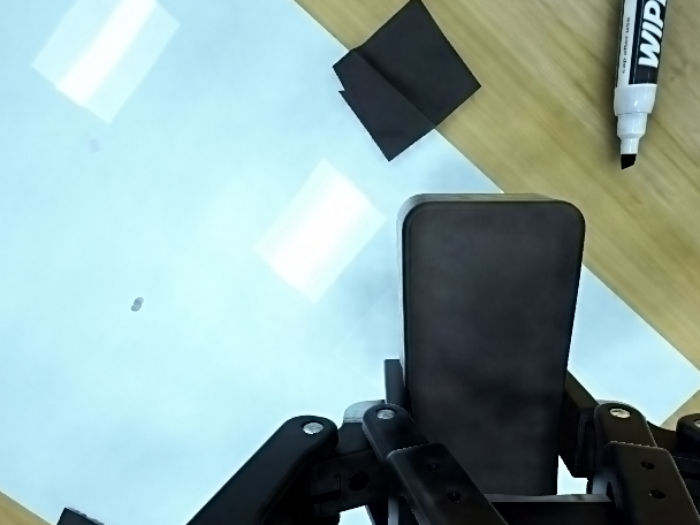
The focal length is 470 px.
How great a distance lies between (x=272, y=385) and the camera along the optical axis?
0.249 metres

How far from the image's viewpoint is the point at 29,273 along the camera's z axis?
9.81 inches

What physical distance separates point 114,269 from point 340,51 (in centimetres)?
15.1

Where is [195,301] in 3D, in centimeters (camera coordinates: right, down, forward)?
(-7.6, 2.0, 24.4)

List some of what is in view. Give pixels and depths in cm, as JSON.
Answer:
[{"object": "marker", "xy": [631, 60], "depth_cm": 19.4}]

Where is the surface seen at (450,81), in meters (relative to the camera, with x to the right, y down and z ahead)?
(0.047, -0.082, 0.215)

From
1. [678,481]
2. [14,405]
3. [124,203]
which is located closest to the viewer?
[678,481]

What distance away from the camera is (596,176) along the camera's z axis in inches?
8.60

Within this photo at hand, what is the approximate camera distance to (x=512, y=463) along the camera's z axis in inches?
5.55

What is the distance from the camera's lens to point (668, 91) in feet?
0.684

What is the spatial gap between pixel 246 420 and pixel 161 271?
89 millimetres

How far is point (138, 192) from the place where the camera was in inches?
9.31

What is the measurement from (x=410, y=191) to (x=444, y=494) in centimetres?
16.1

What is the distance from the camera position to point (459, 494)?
0.081 meters

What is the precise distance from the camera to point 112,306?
24.9cm

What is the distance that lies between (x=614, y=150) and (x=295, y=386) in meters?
0.195

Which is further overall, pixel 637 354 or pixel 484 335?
pixel 637 354
